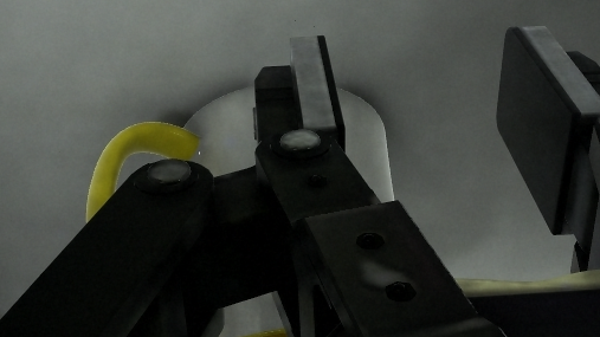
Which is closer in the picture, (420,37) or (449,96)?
(420,37)

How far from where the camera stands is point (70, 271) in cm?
10.3

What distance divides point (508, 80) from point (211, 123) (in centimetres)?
17.5

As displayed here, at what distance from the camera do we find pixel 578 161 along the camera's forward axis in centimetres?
13.7

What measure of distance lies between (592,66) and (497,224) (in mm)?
289

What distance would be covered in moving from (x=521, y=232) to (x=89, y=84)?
234mm

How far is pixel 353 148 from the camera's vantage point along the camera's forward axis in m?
0.320

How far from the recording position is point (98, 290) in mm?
100

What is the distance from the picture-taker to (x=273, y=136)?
12.7cm

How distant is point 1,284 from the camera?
1.467ft

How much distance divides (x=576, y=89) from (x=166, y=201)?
6.8 centimetres

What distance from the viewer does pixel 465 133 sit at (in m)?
0.368

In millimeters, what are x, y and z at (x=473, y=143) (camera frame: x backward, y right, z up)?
(-376, 72, 10)

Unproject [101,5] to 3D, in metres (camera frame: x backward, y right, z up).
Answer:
(-0.286, -0.063, 0.052)

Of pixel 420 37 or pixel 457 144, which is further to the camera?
pixel 457 144

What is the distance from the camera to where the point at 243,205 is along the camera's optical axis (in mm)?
123

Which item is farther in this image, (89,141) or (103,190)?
(89,141)

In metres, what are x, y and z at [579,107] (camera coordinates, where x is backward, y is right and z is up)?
(-0.137, 0.042, 0.009)

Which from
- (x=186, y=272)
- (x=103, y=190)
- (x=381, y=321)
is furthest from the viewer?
(x=103, y=190)

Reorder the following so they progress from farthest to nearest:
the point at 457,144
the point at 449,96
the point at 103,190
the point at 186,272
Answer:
the point at 457,144
the point at 449,96
the point at 103,190
the point at 186,272

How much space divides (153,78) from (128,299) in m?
0.227

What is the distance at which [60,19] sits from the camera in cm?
28.9

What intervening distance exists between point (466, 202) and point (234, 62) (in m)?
0.153
